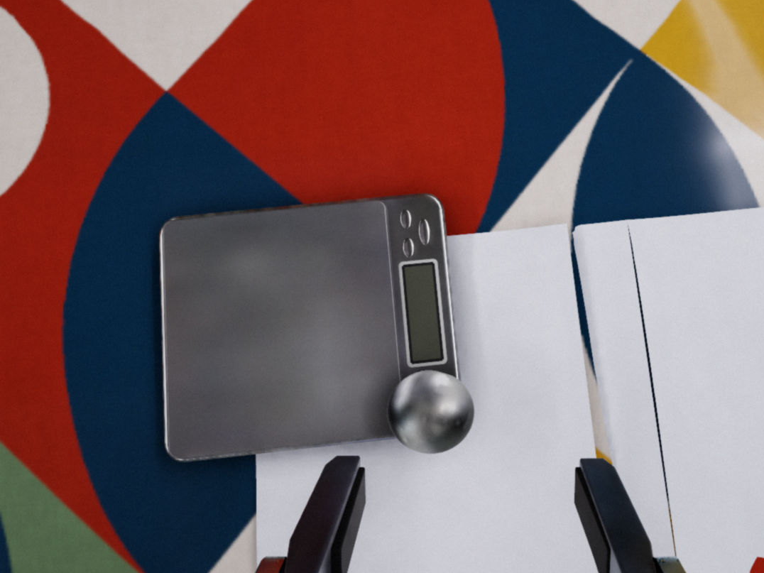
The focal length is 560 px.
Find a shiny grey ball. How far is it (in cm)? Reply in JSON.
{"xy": [423, 402], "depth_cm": 21.1}
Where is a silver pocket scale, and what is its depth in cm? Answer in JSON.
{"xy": [352, 317], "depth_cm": 24.1}
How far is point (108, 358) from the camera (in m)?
0.255
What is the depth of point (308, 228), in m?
0.247
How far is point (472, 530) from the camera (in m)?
0.245
